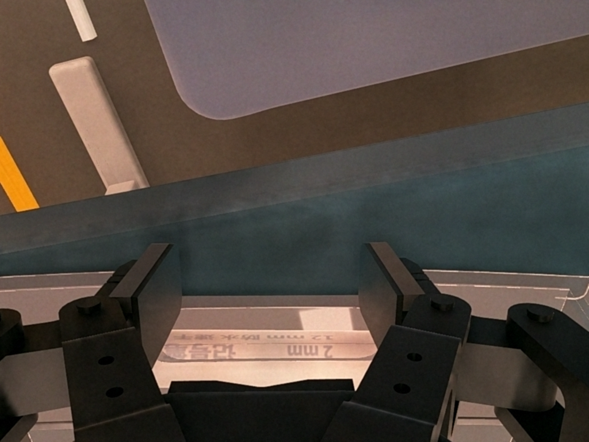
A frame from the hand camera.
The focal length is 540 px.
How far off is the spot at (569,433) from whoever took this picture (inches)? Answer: The distance between the lens and the spot at (569,433) is 3.6 inches.
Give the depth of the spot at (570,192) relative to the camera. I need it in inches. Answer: In camera coordinates, the spot at (570,192) has a depth of 6.3 inches.
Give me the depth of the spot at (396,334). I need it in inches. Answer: The depth at the spot at (396,334) is 3.7 inches.
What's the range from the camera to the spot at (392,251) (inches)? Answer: In camera coordinates, the spot at (392,251) has a depth of 5.8 inches.
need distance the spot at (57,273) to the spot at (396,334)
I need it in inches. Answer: The actual distance between the spot at (57,273) and the spot at (396,334) is close to 4.9 inches.
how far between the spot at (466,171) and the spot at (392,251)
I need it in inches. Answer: From the spot at (466,171) to the spot at (392,251) it is 1.4 inches.
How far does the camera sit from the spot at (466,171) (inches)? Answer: The camera is separated from the spot at (466,171) by 6.2 inches.
